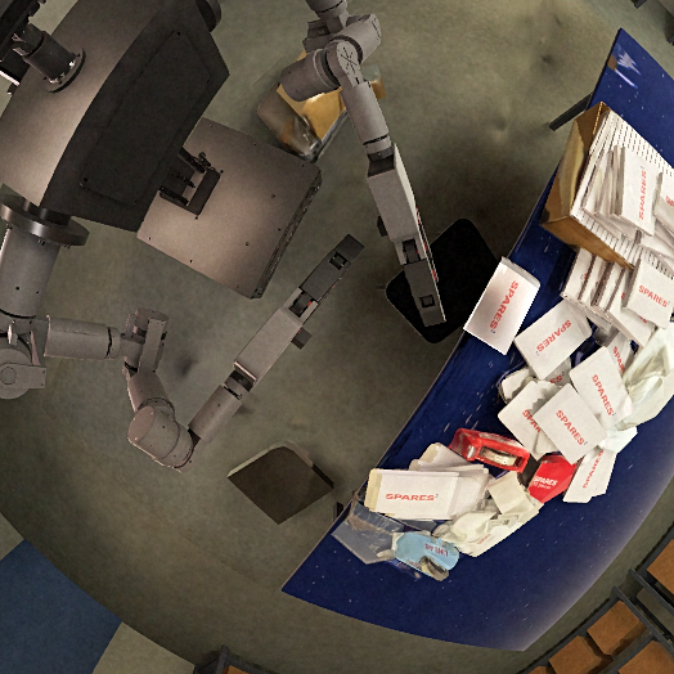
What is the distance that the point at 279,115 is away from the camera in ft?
4.651

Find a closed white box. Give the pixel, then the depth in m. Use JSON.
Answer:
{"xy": [650, 305], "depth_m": 0.723}

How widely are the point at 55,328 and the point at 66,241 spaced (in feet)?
0.699

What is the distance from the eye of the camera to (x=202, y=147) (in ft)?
3.768

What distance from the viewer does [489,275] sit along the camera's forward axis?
4.176 ft

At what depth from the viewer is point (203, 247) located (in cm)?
119.7

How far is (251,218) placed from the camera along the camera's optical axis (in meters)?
1.183

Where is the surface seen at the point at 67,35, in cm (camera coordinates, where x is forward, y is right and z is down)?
(26.6, -36.8, -38.2)

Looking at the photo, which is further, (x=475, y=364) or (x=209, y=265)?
(x=209, y=265)

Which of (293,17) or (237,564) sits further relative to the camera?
(237,564)

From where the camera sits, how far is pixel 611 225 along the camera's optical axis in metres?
0.689

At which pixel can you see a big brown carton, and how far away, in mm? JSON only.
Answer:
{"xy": [582, 144], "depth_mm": 725}

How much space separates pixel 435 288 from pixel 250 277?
2.595ft

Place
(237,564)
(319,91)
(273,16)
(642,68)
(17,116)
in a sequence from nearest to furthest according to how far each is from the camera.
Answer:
(17,116), (319,91), (642,68), (273,16), (237,564)

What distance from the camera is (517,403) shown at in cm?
86.6

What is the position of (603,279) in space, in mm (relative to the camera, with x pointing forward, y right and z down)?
(782, 710, -146)

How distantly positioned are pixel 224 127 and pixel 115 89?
973 mm

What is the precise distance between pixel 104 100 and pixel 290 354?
4.602ft

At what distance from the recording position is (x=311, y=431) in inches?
67.17
